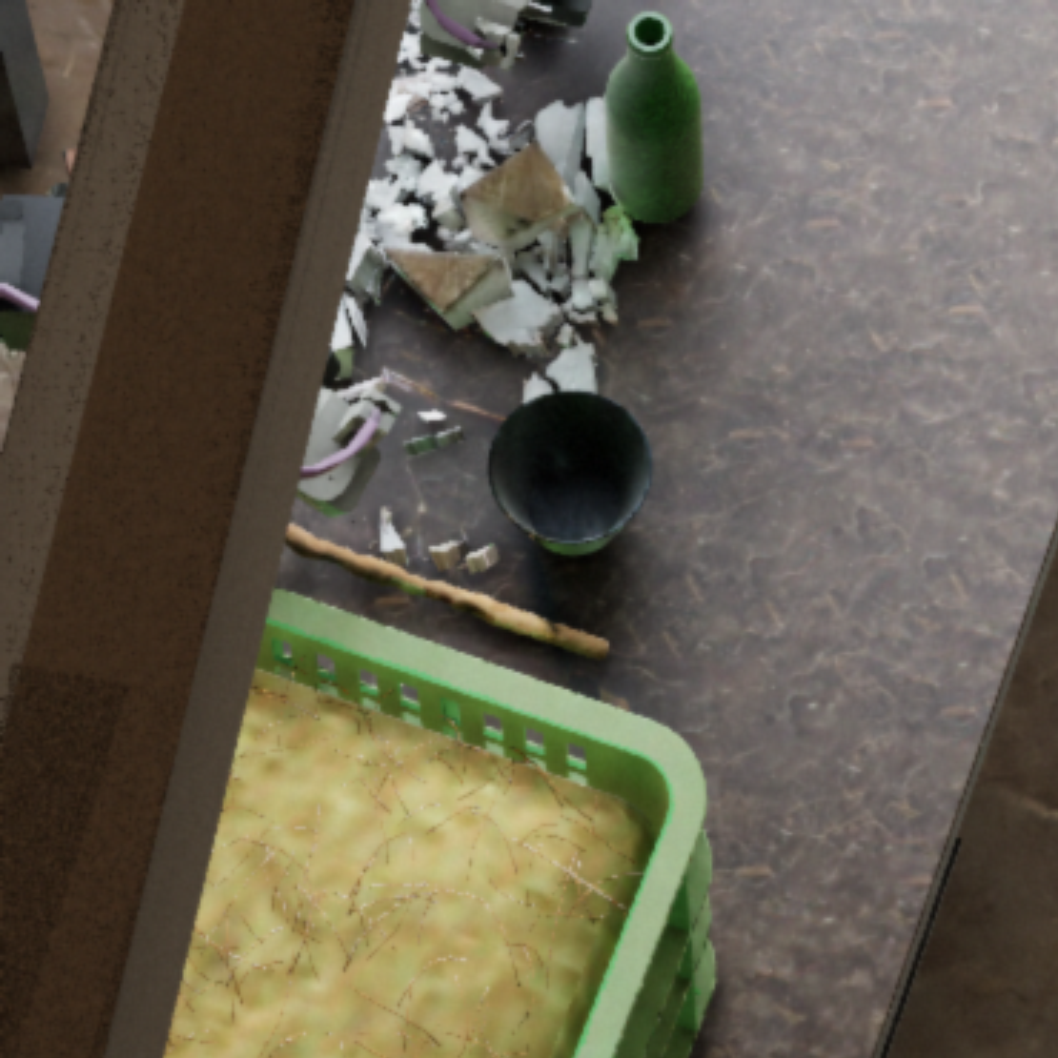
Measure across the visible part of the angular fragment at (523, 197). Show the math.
True size ~ 6.3 cm
Opposite edges: (472, 232), (559, 174)
Size in pixels = sqrt((559 - 472)**2 + (232 - 174)**2) = 105 px
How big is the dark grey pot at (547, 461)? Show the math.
True size ~ 9.2 cm
Opposite edges: (514, 523), (625, 412)
Size in pixels = sqrt((625 - 514)**2 + (523 - 412)**2) = 157 px
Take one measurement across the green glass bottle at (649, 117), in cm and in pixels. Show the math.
True size ~ 5.5 cm
Opposite edges: (606, 120), (700, 114)
Size in pixels = sqrt((700 - 606)**2 + (120 - 114)**2) = 94 px
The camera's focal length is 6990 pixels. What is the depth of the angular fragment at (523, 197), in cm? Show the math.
Distance from the camera = focal length * true size / size in pixels = 6990 * 6.3 / 105 = 419.4 cm
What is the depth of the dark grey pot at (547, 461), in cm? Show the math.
Distance from the camera = focal length * true size / size in pixels = 6990 * 9.2 / 157 = 409.6 cm
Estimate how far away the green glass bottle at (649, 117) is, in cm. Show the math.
Distance from the camera = focal length * true size / size in pixels = 6990 * 5.5 / 94 = 409.0 cm
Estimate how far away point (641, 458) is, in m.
4.08
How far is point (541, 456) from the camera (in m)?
4.12
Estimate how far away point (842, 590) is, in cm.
412.2
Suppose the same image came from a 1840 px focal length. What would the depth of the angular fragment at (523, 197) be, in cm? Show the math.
Distance from the camera = focal length * true size / size in pixels = 1840 * 6.3 / 105 = 110.4 cm
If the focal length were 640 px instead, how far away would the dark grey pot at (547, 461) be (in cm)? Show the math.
Distance from the camera = focal length * true size / size in pixels = 640 * 9.2 / 157 = 37.5 cm
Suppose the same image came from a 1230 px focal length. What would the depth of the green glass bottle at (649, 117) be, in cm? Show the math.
Distance from the camera = focal length * true size / size in pixels = 1230 * 5.5 / 94 = 72.0 cm
